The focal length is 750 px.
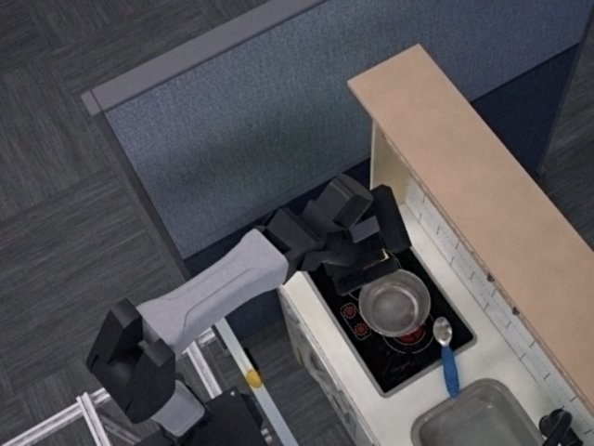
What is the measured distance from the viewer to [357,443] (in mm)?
1560

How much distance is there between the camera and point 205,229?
1.463 metres

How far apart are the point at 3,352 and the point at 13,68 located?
95.5cm

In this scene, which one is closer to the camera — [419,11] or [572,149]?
[419,11]

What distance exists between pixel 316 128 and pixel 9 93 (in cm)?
140.2

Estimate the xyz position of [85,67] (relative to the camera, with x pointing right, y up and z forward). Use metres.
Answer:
(-0.683, 0.503, 2.412)

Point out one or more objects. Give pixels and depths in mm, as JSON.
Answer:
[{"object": "metal pot", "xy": [400, 307], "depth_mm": 1291}, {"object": "spoon", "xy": [443, 326], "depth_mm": 1269}]

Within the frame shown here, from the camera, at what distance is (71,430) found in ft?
6.304

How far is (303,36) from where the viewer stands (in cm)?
117.3

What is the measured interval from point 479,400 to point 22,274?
138.3 centimetres

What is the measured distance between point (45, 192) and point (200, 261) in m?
0.890

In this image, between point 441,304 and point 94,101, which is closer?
point 94,101

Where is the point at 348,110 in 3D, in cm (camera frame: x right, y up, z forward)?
(9.7, 21.1, 139.8)

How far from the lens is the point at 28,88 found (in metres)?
2.391

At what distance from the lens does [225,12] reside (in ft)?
8.104

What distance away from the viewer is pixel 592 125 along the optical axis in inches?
86.57

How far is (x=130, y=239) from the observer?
2.141 m

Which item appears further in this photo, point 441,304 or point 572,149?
point 572,149
